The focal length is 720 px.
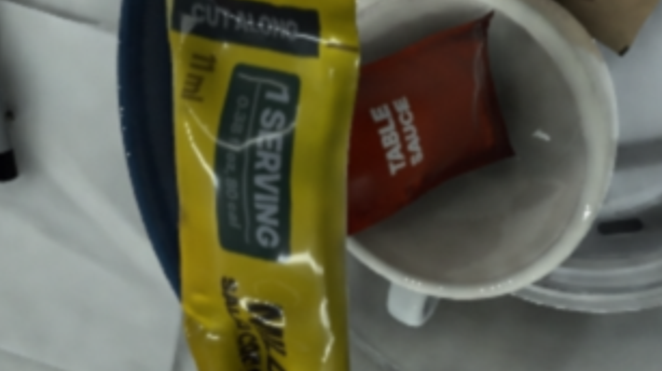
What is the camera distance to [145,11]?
0.14m

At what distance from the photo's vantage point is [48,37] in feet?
0.70

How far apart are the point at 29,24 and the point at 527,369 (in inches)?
6.69

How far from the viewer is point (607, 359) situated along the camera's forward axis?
0.572 ft

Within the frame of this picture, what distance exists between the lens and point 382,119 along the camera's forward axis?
14.6 cm

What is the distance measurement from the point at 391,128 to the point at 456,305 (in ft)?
0.22

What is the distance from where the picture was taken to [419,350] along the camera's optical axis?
177 millimetres

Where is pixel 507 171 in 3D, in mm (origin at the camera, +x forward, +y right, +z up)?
(172, 42, 3)

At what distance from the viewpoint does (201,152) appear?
9.4 cm

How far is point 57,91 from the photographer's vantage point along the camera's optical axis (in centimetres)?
21.9

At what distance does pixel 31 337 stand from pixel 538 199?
0.604 feet

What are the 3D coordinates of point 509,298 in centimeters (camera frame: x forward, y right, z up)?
(19.4, 4.9, -3.1)

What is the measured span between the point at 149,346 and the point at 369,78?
0.14 meters

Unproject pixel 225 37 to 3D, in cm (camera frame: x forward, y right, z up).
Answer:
(9.4, -1.4, 1.9)

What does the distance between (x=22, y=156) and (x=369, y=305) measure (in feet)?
0.41

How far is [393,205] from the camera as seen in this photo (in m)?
0.16

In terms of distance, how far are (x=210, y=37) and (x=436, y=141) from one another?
70 millimetres

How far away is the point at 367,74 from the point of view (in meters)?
0.15
